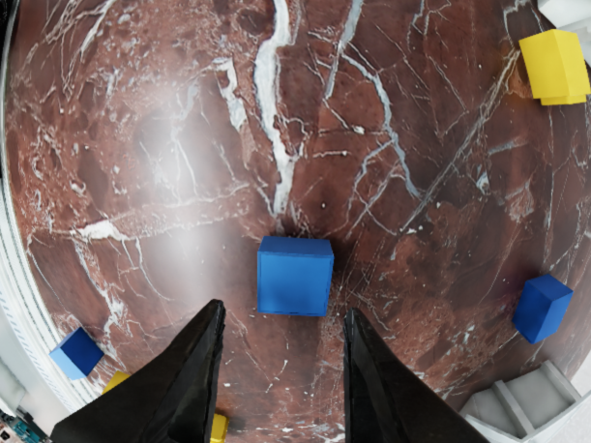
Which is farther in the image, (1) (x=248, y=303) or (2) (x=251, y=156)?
(1) (x=248, y=303)

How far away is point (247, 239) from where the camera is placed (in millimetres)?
132

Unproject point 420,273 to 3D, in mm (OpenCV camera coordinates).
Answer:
(71, 30, 138)

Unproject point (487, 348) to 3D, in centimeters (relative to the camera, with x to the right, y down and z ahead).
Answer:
(15.9, 10.9, 16.2)

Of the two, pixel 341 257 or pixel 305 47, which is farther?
pixel 341 257

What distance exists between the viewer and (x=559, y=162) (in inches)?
4.54

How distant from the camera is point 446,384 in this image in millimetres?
173

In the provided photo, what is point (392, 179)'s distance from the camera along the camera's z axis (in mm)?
122

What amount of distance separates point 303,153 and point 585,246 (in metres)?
0.271

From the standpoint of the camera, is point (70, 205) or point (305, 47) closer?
point (305, 47)

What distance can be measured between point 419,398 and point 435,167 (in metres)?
0.108

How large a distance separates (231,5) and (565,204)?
0.257 meters

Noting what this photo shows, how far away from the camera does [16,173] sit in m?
0.121

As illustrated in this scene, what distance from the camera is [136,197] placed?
0.414 ft

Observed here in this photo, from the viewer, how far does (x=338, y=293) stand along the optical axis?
0.141m

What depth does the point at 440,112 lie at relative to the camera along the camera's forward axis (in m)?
0.111

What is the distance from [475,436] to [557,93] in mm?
167
